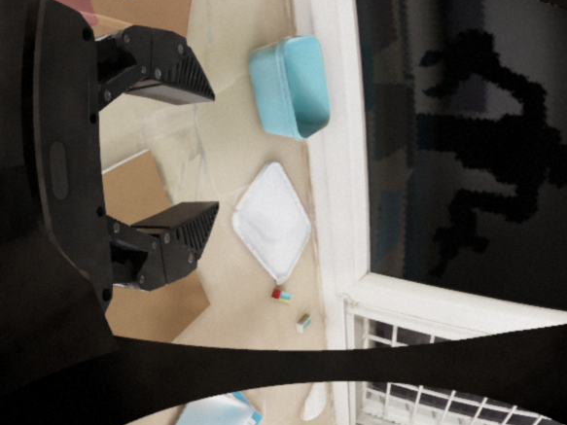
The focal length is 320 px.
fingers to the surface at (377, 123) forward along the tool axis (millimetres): 295
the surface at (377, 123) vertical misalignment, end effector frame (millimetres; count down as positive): -38
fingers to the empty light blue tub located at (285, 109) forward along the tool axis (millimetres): 198
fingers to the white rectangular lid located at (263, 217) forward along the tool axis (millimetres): 242
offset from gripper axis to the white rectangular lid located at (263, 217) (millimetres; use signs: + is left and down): 14, 99
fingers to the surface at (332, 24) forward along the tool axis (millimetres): 260
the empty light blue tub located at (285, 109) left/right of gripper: right
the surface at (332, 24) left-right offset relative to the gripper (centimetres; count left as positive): -8.4
